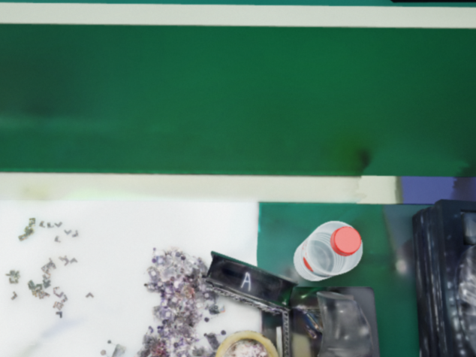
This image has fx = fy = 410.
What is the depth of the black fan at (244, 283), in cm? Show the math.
Physical span ≈ 11.2 cm
Edge pixels: (208, 270), (289, 299)
Span in pixels = √((289 - 208)² + (299 - 270)²) = 86 px
Distance from the camera = focal length × physical span / span in pixels = 410 × 11.2 / 86 = 53.4 cm
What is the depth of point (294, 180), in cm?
69.6
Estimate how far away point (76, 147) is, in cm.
71.8
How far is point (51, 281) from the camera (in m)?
0.65
